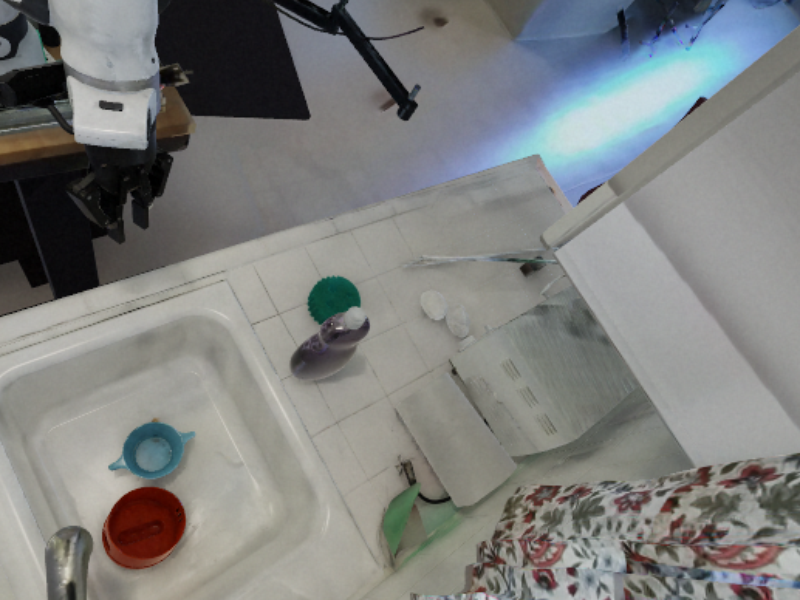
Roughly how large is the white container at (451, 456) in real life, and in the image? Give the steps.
Physical size ≈ 20.0 cm
Edge pixels: (419, 388), (490, 491)
Apparent size = √((490 − 419)² + (491 − 388)²) = 125 px
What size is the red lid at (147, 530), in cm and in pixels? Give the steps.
Physical size ≈ 12.6 cm
Edge pixels: (113, 508), (174, 548)
Apparent size = √((174 − 113)² + (548 − 508)²) = 73 px
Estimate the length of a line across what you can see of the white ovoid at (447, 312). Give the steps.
Physical size ≈ 11.8 cm
Edge pixels: (422, 295), (468, 327)
Apparent size = √((468 − 422)² + (327 − 295)²) = 56 px
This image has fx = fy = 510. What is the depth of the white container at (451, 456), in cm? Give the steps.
Distance = focal length × physical size / apparent size = 510 × 20.0 / 125 = 81.6 cm
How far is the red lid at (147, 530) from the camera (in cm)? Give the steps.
Distance = focal length × physical size / apparent size = 510 × 12.6 / 73 = 88.0 cm
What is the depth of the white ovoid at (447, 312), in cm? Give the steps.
Distance = focal length × physical size / apparent size = 510 × 11.8 / 56 = 107.5 cm
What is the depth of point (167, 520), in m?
0.917
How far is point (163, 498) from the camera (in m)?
0.914
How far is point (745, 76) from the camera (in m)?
0.366
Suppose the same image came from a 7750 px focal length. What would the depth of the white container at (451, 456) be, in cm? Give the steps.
Distance = focal length × physical size / apparent size = 7750 × 20.0 / 125 = 1240.0 cm
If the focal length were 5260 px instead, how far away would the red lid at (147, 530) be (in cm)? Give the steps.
Distance = focal length × physical size / apparent size = 5260 × 12.6 / 73 = 907.9 cm
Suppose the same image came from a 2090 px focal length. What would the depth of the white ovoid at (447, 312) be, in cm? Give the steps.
Distance = focal length × physical size / apparent size = 2090 × 11.8 / 56 = 440.4 cm
